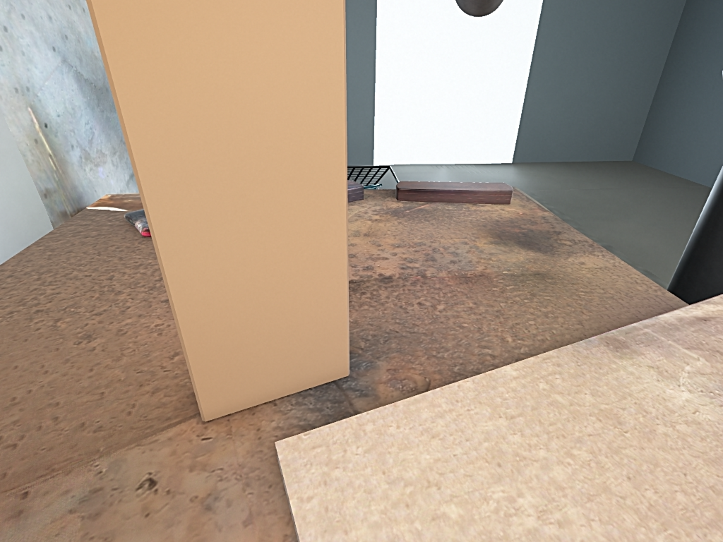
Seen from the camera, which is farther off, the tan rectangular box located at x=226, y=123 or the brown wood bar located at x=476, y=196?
I think the brown wood bar.

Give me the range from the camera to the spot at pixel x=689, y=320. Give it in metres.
Somewhere near 0.364 m.

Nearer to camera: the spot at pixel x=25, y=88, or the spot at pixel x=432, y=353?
I'd say the spot at pixel x=432, y=353.

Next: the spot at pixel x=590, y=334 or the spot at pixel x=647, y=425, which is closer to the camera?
The spot at pixel x=647, y=425, by the look of it.

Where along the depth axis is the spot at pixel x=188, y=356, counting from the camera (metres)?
Roughly 0.251 m from the viewpoint.

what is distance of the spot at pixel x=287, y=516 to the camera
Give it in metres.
Maybe 0.226 m.

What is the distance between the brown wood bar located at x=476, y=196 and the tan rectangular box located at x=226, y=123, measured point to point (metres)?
It comes to 0.567 m.

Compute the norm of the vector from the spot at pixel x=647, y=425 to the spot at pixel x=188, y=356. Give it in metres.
roughly 0.305 m

